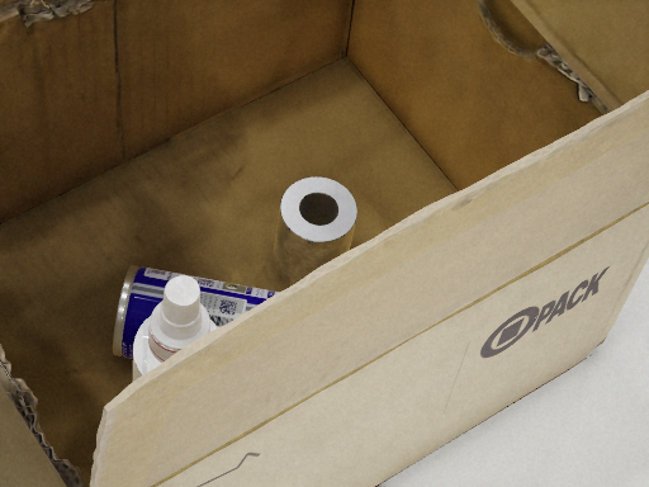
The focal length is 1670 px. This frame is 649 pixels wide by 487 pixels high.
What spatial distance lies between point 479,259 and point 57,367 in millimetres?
268

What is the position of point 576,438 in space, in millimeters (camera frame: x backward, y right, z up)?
(-831, 126, -97)

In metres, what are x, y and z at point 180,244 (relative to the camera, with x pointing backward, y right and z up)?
(-0.860, -0.074, 0.000)

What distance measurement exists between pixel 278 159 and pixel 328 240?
9.7 centimetres

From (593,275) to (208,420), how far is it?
9.04 inches

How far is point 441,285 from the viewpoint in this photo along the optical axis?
634 mm

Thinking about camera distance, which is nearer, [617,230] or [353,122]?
[617,230]

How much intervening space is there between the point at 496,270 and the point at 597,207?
0.167ft

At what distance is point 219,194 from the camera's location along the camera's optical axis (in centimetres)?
87.9

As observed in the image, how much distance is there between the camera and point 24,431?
623mm

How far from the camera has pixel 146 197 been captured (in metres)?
0.873

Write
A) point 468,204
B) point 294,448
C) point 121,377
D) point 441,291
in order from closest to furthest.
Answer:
point 468,204 → point 441,291 → point 294,448 → point 121,377

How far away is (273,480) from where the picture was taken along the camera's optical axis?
2.298 ft

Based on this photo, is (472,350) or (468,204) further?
(472,350)

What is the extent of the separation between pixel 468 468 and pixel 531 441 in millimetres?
36

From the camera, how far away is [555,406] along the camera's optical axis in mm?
839

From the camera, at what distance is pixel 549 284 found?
721 millimetres

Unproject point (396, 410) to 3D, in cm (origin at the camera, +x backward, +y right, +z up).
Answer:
(-72.9, 3.1, -7.3)

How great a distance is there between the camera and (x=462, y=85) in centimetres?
84.2

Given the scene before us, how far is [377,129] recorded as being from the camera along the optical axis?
2.993ft

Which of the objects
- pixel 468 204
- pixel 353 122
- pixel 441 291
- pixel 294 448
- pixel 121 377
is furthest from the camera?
pixel 353 122

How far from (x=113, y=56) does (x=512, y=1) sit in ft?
0.637

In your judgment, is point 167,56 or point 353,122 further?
point 353,122
